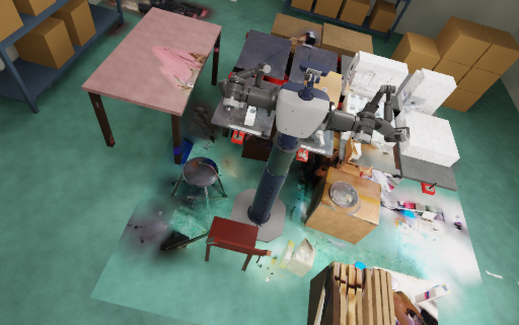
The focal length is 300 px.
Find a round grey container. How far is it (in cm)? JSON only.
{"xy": [337, 187], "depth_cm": 251.6}
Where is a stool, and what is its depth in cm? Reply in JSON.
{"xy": [195, 174], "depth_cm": 238.7}
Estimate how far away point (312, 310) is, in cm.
222.8
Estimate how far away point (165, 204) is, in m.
2.642
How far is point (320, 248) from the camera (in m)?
2.667
